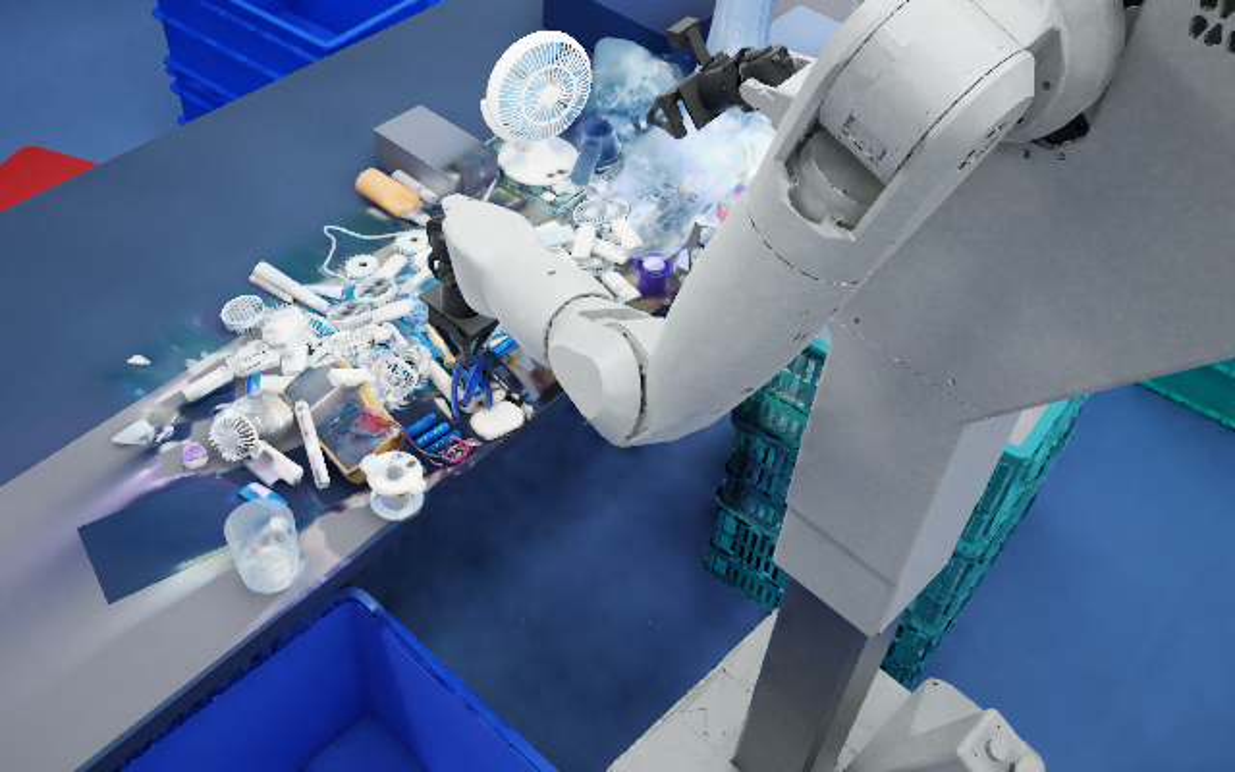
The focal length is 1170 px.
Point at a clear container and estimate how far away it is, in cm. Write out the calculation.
Position in the image: (247, 529)
Edges: (252, 500), (275, 592)
Size in pixels = sqrt((275 - 252)^2 + (592 - 500)^2) = 95 px
Real size: about 11.3 cm
Distance = focal length * real size / size in pixels = 1170 * 11.3 / 95 = 139.2 cm
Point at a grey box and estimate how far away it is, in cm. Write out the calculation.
Position in the image: (406, 145)
Edges: (382, 125), (488, 188)
Size in pixels = sqrt((488 - 382)^2 + (188 - 125)^2) = 123 px
Real size: about 20.7 cm
Distance = focal length * real size / size in pixels = 1170 * 20.7 / 123 = 196.9 cm
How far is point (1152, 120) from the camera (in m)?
0.807
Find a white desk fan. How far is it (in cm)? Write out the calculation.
Position in the image: (527, 159)
Edges: (519, 183), (547, 31)
Size in pixels = sqrt((547 - 519)^2 + (183 - 31)^2) = 155 px
Real size: about 25.2 cm
Distance = focal length * real size / size in pixels = 1170 * 25.2 / 155 = 190.2 cm
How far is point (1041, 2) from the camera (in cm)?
75.7
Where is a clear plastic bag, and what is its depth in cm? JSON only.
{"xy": [711, 161], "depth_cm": 189.1}
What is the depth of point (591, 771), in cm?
207.6
